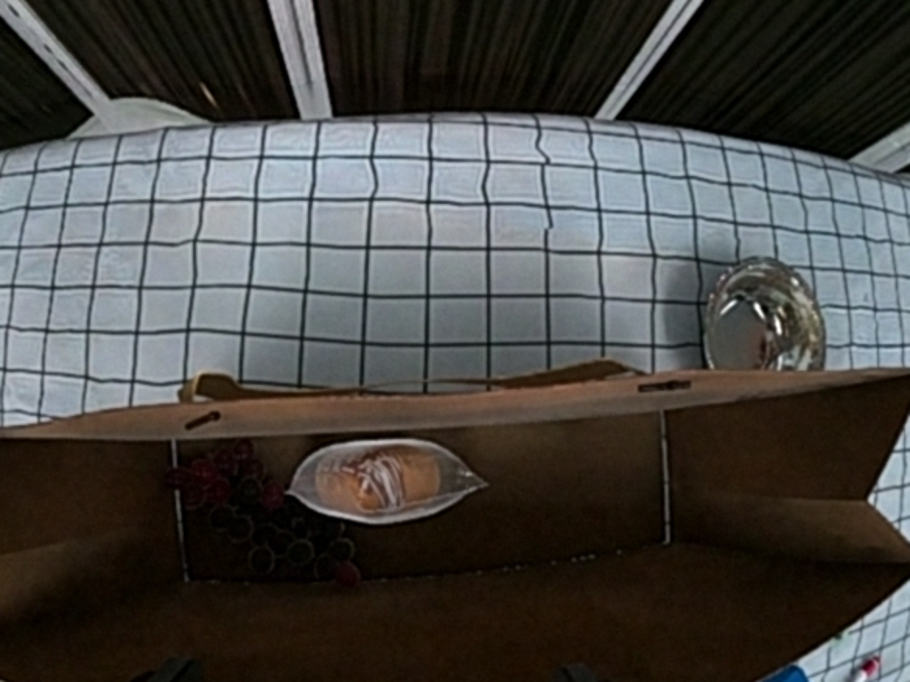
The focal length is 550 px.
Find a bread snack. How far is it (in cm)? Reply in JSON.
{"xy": [350, 491], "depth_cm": 31.4}
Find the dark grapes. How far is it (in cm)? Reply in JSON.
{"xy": [271, 527], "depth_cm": 37.3}
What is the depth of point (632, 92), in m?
0.842
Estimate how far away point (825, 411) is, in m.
0.215
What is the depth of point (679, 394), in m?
0.206
